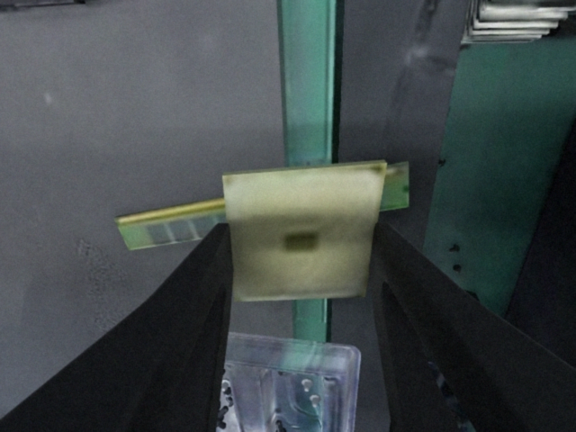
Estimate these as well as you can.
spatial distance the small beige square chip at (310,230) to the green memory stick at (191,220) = 0.076m.
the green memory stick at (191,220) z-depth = 0.145m.
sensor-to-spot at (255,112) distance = 0.121m.
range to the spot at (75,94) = 0.130m.
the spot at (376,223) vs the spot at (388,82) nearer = The spot at (376,223).
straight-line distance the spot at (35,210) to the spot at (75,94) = 0.068m.
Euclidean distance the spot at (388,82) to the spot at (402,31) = 0.016m.
